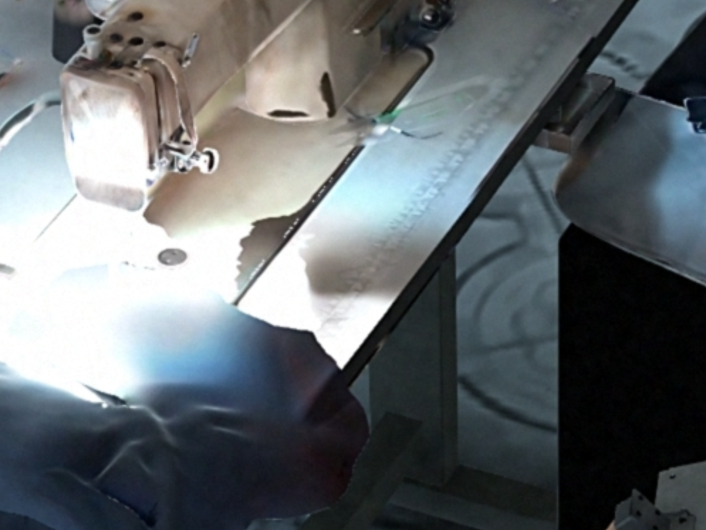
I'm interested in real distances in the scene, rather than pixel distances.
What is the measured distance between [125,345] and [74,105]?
0.626ft

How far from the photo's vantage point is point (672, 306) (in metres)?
3.715

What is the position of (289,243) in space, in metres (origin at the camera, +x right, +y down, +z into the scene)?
(-0.051, -0.017, 3.524)

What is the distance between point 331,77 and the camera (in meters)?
3.642

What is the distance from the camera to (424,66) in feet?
12.202

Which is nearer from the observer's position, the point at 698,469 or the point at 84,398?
the point at 698,469

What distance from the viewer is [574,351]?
12.445ft

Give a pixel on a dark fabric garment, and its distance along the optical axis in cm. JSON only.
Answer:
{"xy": [156, 488], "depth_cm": 323.3}

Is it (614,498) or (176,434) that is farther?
(614,498)

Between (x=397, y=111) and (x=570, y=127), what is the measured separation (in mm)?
155

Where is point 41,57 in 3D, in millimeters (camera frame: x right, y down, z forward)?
(-264, -176, 3745)

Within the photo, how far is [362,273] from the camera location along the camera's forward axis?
137.42 inches

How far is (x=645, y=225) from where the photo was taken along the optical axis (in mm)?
3658

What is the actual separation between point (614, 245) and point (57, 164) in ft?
1.549

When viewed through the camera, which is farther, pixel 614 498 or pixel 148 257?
pixel 614 498

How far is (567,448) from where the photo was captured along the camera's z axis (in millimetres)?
3861

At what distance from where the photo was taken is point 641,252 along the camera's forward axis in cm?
364.8

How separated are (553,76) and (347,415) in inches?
18.17
